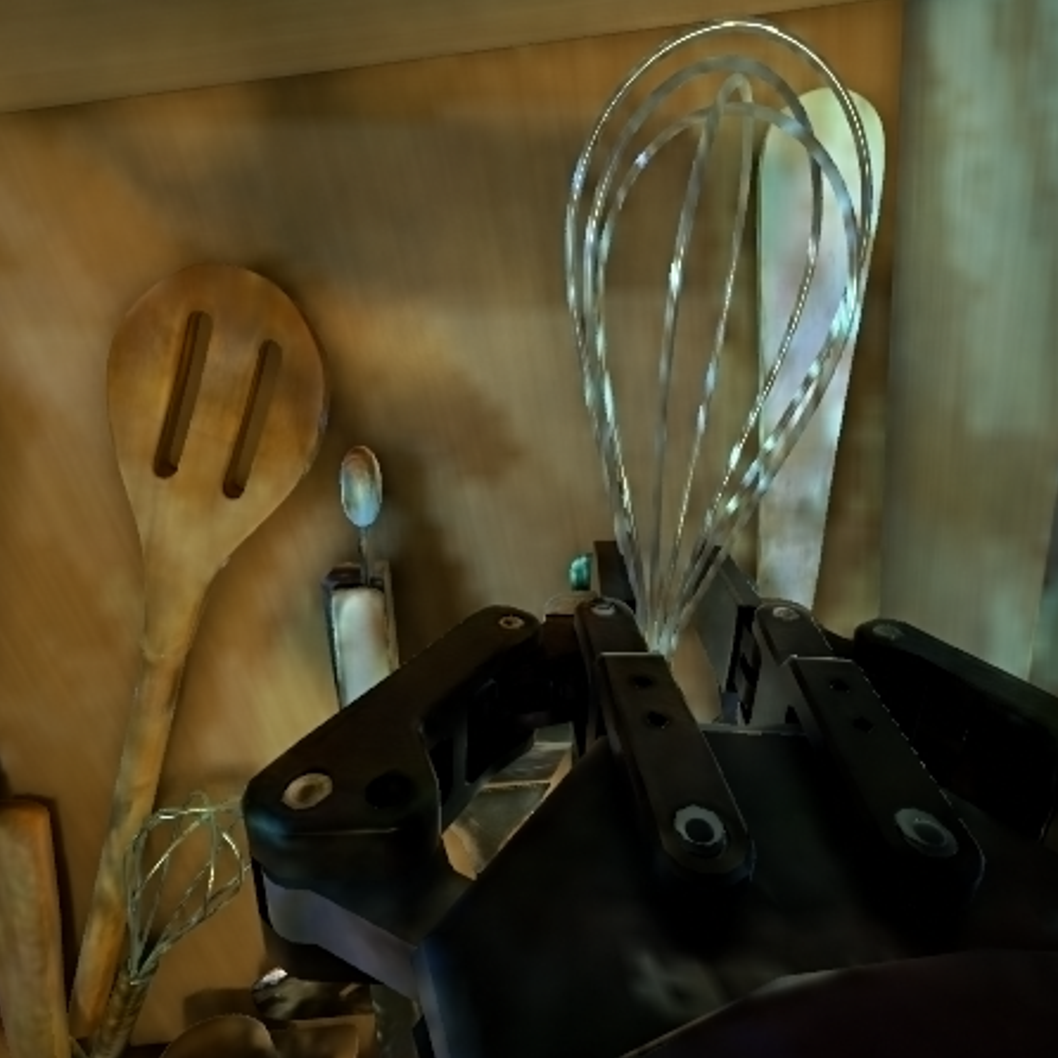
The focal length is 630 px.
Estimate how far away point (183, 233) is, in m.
0.169
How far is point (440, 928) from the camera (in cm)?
6.5
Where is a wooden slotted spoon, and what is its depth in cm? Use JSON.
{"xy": [186, 520], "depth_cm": 18.3}
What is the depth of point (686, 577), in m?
0.162
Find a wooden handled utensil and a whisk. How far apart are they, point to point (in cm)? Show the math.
Wooden handled utensil: at (29, 904), depth ~ 22.1 cm
Whisk: at (750, 24), depth ~ 10.4 cm
Difference across the image ~ 30.9 cm
Depth difference = 22.1 - 10.4 = 11.7 cm
Total distance = sqrt(difference across the image**2 + depth difference**2) = sqrt(30.9**2 + 11.7**2) = 33.0 cm
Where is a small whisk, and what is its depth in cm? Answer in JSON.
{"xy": [122, 1014], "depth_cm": 24.2}
